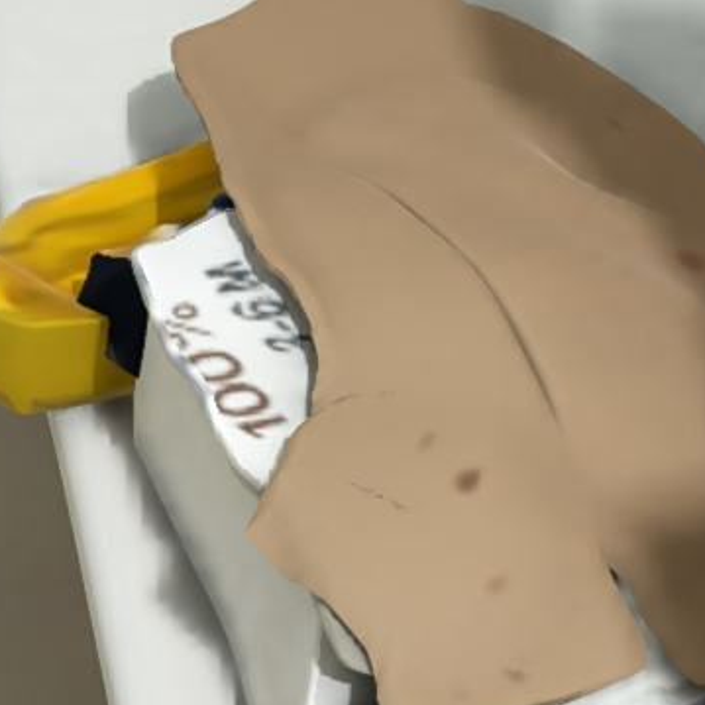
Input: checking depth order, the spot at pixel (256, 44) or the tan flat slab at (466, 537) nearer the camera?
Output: Of the spot at pixel (256, 44) and the tan flat slab at (466, 537), nearest the camera position is the tan flat slab at (466, 537).
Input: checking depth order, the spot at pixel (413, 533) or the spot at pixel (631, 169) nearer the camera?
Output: Of the spot at pixel (413, 533) and the spot at pixel (631, 169), nearest the camera position is the spot at pixel (413, 533).
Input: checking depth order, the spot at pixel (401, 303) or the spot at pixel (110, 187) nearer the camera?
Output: Of the spot at pixel (401, 303) and the spot at pixel (110, 187), nearest the camera position is the spot at pixel (401, 303).
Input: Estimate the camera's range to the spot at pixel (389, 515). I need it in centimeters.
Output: The z-distance from the camera to the spot at pixel (389, 515) is 60 centimeters.
